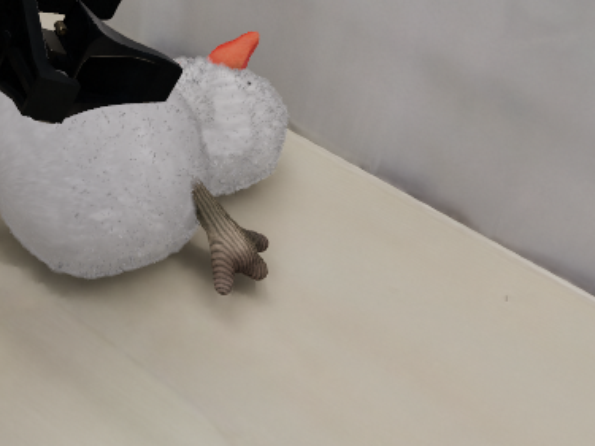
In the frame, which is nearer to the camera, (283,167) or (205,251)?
(205,251)

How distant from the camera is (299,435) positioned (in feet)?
1.811

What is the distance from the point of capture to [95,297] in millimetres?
589

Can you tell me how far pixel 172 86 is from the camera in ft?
1.495

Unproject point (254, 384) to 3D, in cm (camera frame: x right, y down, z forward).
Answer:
(-2.6, 9.8, 56.8)

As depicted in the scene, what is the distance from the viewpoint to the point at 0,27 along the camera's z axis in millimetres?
396

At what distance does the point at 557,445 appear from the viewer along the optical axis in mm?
578

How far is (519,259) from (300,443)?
0.219 metres

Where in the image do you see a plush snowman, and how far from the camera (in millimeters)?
[88,173], 520 millimeters

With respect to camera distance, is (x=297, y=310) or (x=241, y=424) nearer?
(x=241, y=424)

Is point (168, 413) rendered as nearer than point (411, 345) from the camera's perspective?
Yes

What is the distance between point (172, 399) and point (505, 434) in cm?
20.0

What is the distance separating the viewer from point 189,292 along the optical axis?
603 mm

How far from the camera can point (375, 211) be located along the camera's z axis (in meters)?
0.676

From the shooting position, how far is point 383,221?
26.42 inches

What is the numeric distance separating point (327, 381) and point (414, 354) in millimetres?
62

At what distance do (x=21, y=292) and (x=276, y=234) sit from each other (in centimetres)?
17.8

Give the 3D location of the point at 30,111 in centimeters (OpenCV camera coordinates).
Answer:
(-10.9, -4.6, 37.4)
